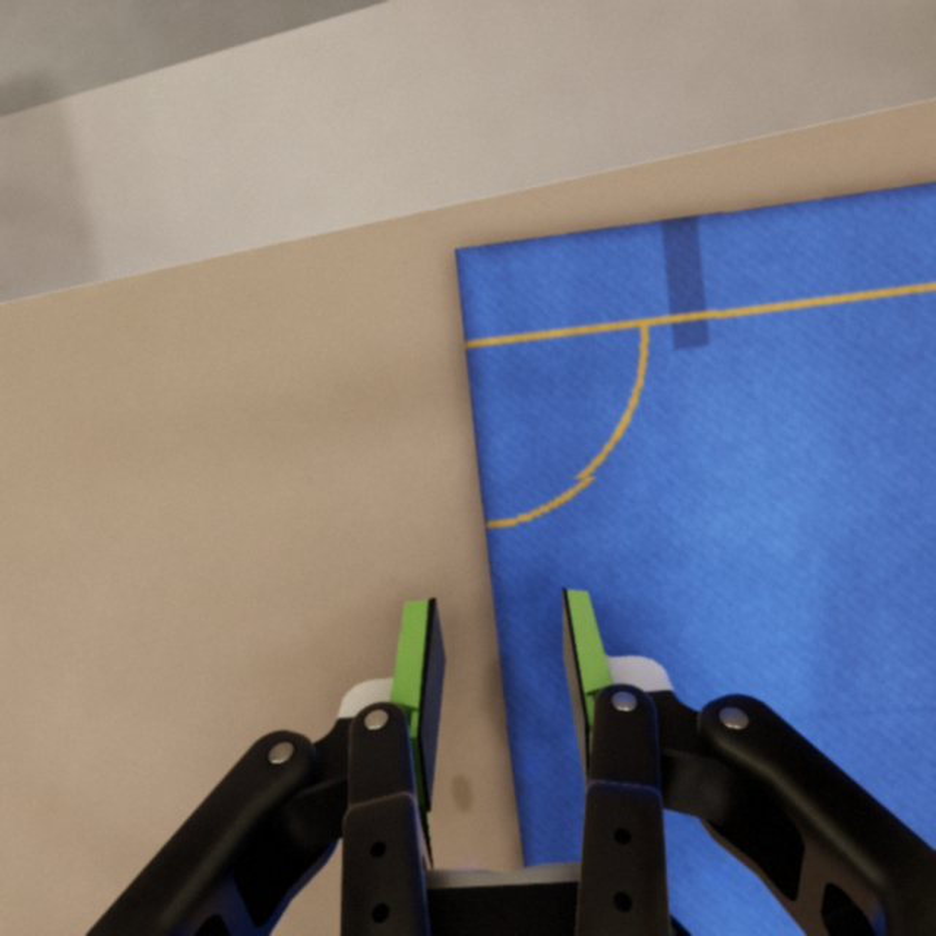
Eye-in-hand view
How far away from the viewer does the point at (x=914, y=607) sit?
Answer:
Roughly 0.167 m.
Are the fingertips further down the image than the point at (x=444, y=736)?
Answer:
No.
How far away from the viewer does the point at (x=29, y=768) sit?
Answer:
Roughly 0.198 m.
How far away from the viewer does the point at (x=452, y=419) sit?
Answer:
Roughly 0.182 m.
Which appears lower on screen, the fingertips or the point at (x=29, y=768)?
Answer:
In the picture, the point at (x=29, y=768) appears lower than the fingertips.
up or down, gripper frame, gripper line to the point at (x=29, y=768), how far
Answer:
0.072 m down.
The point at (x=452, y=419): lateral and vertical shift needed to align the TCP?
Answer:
Approximately 0.016 m left and 0.046 m up.
